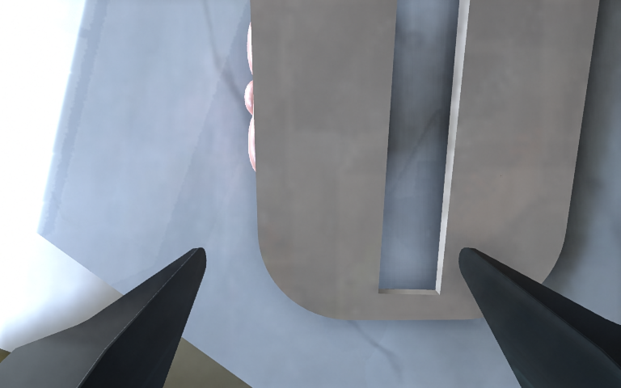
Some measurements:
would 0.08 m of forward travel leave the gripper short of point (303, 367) no
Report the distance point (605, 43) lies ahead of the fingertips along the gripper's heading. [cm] About 4.9 cm, forward only.
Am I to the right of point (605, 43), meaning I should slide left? no
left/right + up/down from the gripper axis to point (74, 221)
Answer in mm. To center point (74, 221) on the tool axis, the gripper moves 155 mm left and 46 mm down.
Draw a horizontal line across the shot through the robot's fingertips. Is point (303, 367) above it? No.
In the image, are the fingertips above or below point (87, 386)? In the image, the fingertips are above point (87, 386).
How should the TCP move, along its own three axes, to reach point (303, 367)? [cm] Move the gripper 0.9 cm left, 9.9 cm down and 3.6 cm forward.
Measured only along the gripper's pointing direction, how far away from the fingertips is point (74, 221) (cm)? Estimated 9.5 cm.
